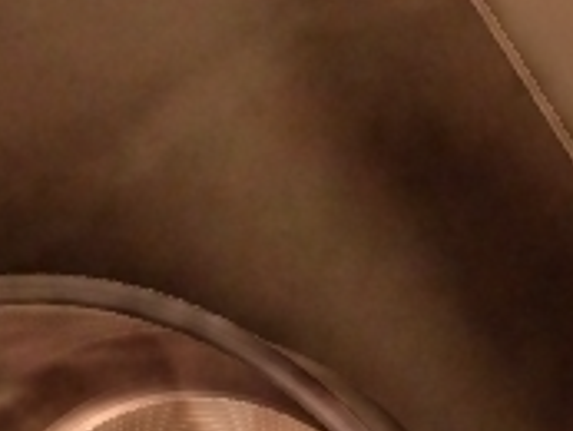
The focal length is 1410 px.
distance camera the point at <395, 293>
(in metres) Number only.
0.211
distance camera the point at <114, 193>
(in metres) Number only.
0.229
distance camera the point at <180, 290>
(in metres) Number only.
0.225
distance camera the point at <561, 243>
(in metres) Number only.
0.201
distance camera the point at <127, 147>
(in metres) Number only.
0.225
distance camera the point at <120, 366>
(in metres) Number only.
0.225
